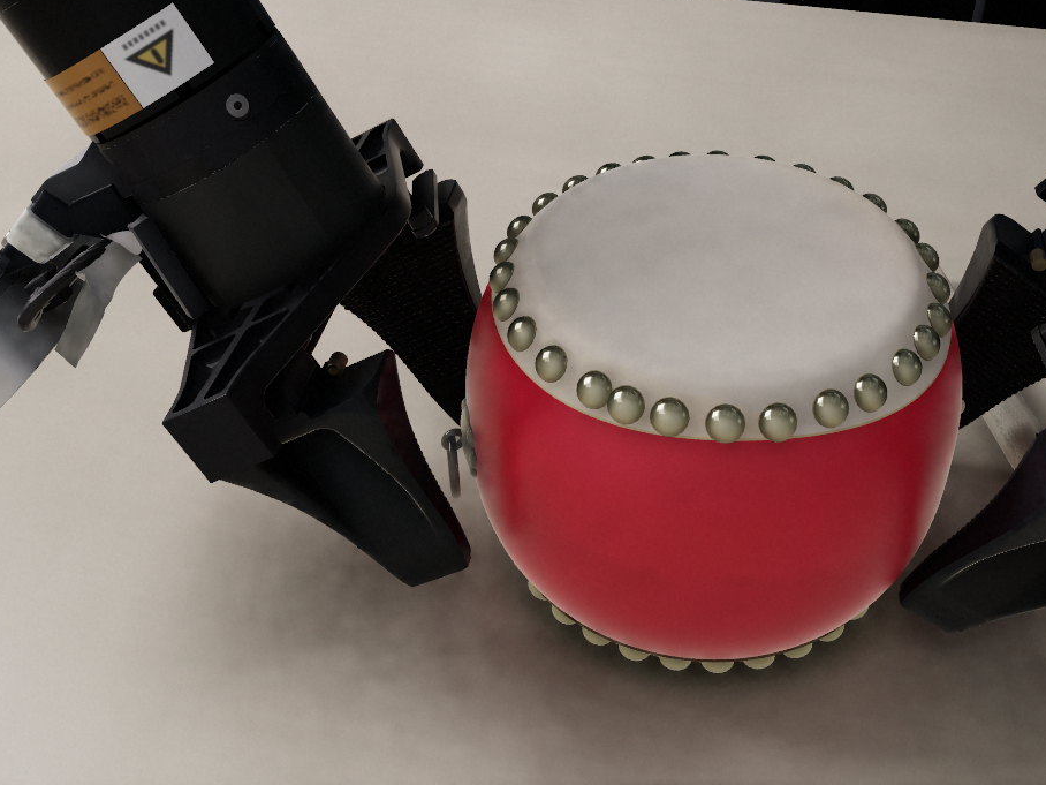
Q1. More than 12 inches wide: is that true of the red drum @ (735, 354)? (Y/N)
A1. N

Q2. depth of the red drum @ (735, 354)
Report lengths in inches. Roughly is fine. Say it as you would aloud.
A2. Thirteen inches

